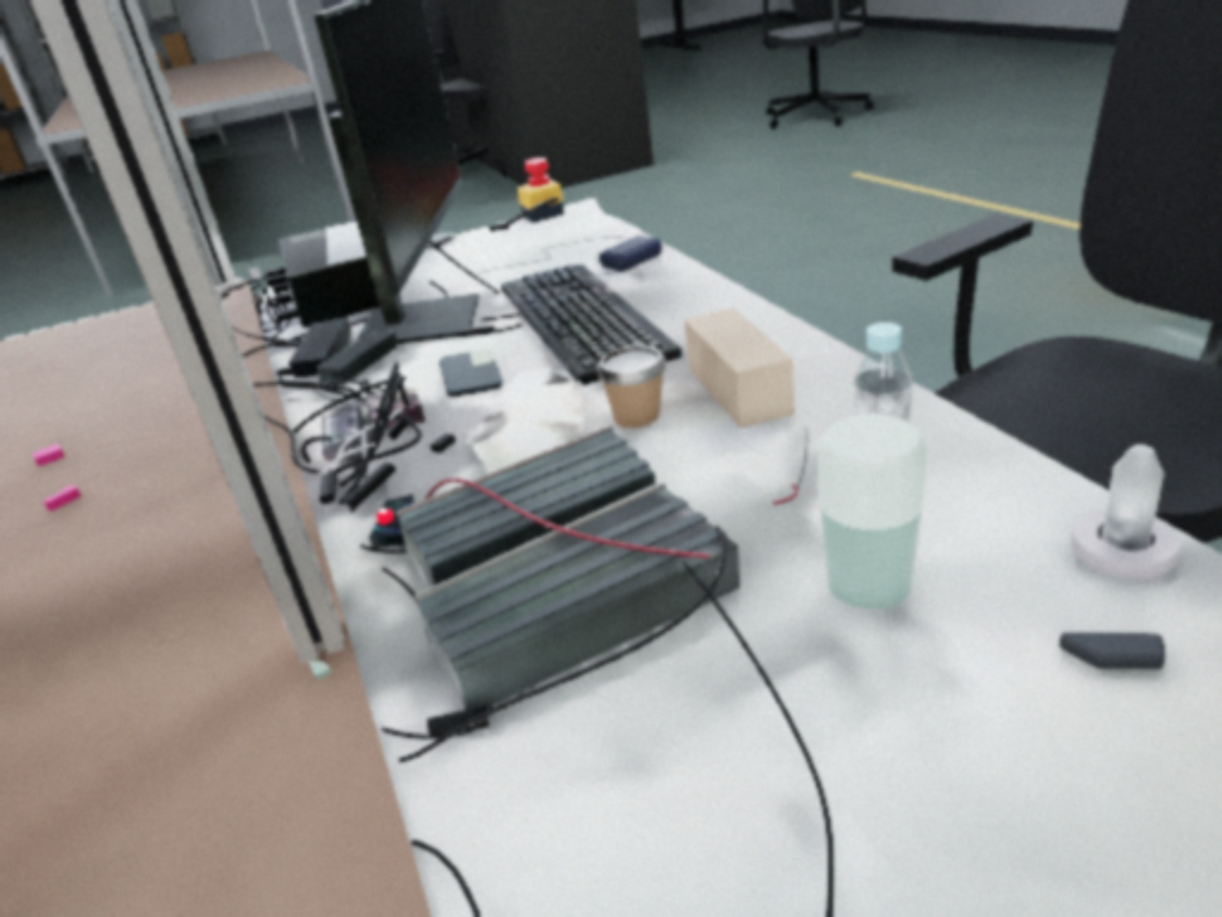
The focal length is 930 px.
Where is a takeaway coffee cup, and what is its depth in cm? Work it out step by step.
Pixel: (643, 364)
Opposite edges: (631, 346), (631, 427)
Span in pixels = 427 − 346 = 81 px
Physical span ≈ 10.0 cm
Depth = focal length × physical span / span in pixels = 930 × 10.0 / 81 = 114.8 cm
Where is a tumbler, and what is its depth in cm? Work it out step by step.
Pixel: (879, 490)
Opposite edges: (871, 413), (871, 608)
Span in pixels = 608 − 413 = 195 px
Physical span ≈ 16.2 cm
Depth = focal length × physical span / span in pixels = 930 × 16.2 / 195 = 77.3 cm
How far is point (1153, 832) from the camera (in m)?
0.569
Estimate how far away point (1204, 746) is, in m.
0.617
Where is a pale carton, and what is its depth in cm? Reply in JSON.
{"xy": [753, 357], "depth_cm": 104.5}
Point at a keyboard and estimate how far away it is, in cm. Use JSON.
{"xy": [547, 306], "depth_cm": 141.7}
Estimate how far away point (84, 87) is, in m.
0.576
